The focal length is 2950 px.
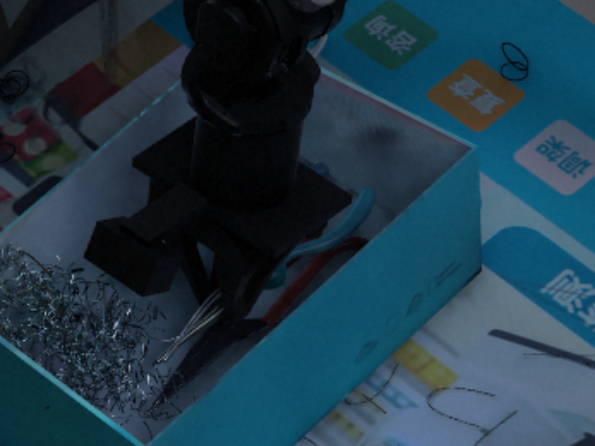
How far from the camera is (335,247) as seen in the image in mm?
1711

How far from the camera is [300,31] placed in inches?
58.62

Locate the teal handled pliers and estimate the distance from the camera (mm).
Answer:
[340, 230], 1678 mm

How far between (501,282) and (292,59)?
26.7cm

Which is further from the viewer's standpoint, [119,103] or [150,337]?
[119,103]

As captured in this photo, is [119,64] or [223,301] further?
[119,64]

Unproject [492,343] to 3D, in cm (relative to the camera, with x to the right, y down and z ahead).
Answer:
(11.2, 6.9, 168.3)

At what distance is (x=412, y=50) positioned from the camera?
182.9 cm

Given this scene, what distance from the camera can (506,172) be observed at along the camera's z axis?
1.764 metres

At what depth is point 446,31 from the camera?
6.032ft

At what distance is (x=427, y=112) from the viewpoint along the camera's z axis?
1.796 m

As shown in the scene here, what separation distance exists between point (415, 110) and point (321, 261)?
142 mm

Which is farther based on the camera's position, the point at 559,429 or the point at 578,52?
the point at 578,52

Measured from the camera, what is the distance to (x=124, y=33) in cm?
184.4

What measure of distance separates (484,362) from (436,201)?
4.19 inches

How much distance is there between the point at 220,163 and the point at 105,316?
0.344 feet

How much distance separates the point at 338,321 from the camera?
5.272ft

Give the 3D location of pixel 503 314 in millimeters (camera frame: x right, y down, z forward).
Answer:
(118, 53, 1696)
